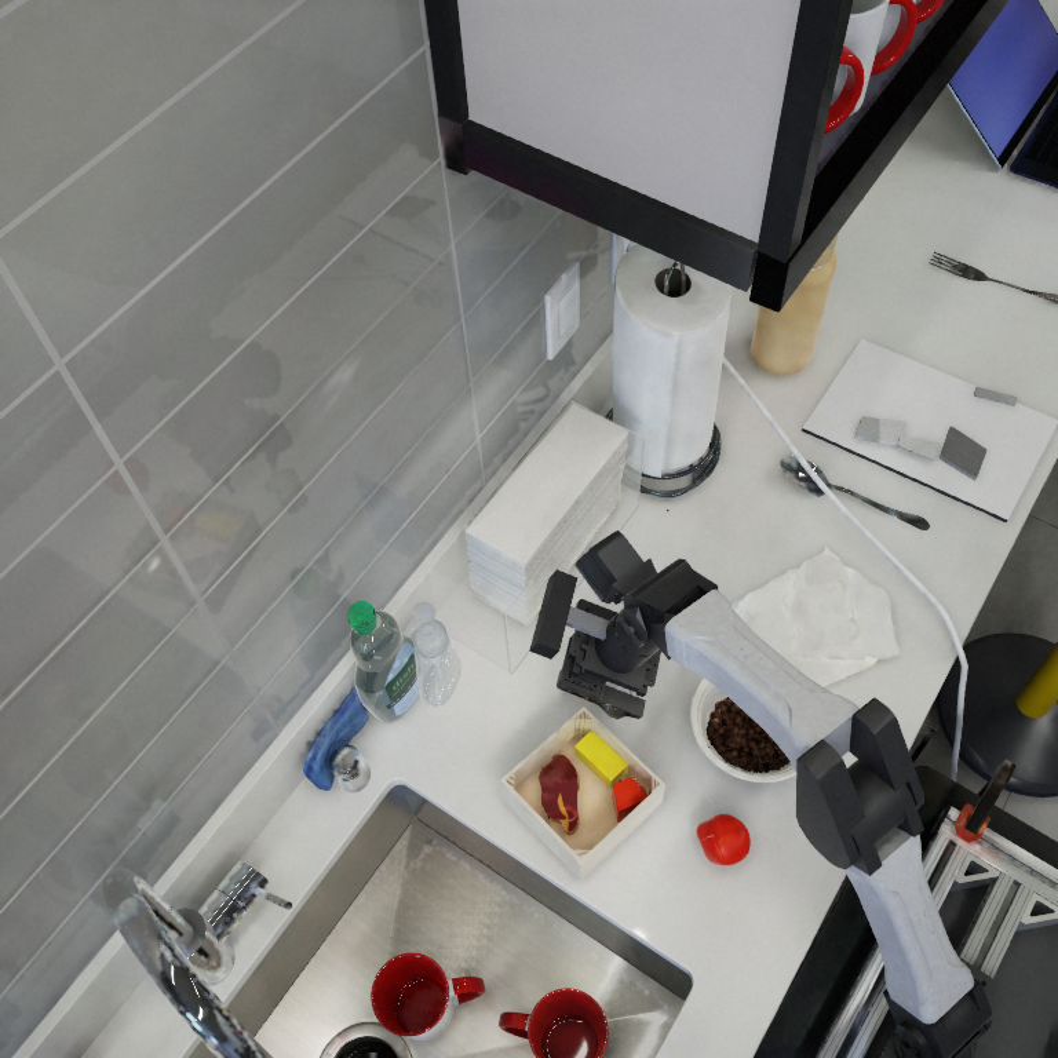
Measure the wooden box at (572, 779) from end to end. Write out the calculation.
Actual size ≈ 14.1 cm
Opposite edges: (539, 745), (626, 836)
Size in the image = √((626 − 539)² + (836 − 745)²) = 126 px
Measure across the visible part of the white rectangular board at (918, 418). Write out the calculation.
Actual size ≈ 29.9 cm
Opposite edges: (833, 380), (1032, 469)
Size in the image = √((1032 − 833)² + (469 − 380)²) = 218 px
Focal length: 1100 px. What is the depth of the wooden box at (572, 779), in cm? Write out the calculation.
Distance from the camera = focal length × actual size ÷ size in the image = 1100 × 14.1 ÷ 126 = 123.1 cm
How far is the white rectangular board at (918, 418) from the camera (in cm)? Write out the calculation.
Distance from the camera = focal length × actual size ÷ size in the image = 1100 × 29.9 ÷ 218 = 150.9 cm
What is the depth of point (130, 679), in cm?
94.5
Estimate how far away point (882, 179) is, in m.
1.848
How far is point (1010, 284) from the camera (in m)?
1.703
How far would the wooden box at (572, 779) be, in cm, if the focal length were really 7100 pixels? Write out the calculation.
Distance from the camera = focal length × actual size ÷ size in the image = 7100 × 14.1 ÷ 126 = 794.5 cm
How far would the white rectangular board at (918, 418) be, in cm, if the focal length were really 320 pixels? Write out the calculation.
Distance from the camera = focal length × actual size ÷ size in the image = 320 × 29.9 ÷ 218 = 43.9 cm
